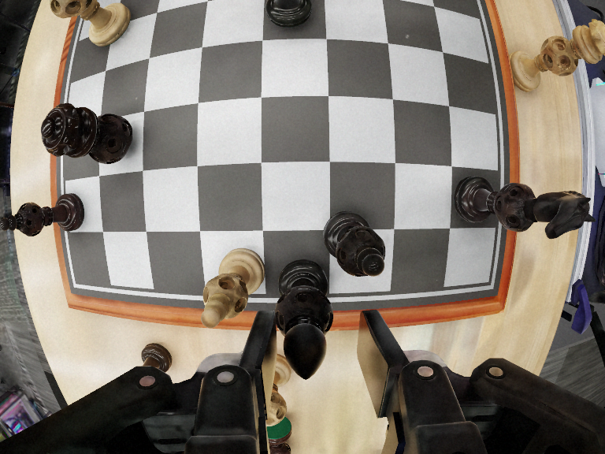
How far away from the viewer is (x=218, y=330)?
19.5 cm

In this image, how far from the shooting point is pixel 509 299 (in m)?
0.192

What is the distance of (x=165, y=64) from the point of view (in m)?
0.145

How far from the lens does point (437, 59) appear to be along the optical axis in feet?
0.473

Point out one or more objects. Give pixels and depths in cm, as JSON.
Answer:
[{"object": "dark chessman", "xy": [25, 217], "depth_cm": 10.8}]

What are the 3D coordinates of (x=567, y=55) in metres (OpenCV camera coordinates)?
(0.179, -0.116, 0.100)

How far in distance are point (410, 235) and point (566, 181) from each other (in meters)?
0.189

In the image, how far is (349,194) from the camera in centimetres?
15.9

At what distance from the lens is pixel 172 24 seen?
14.0cm

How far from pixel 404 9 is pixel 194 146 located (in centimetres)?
16.7

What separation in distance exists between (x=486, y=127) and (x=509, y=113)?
0.028 metres

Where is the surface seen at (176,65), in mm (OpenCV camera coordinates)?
(-81, -104, 145)

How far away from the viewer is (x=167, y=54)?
14.4 centimetres

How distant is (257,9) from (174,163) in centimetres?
11.3

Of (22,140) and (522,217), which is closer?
(522,217)

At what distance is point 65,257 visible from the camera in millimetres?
166

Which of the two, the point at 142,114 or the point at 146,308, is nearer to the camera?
the point at 142,114

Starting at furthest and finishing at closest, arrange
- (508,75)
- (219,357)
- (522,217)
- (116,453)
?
(508,75) > (522,217) > (219,357) > (116,453)
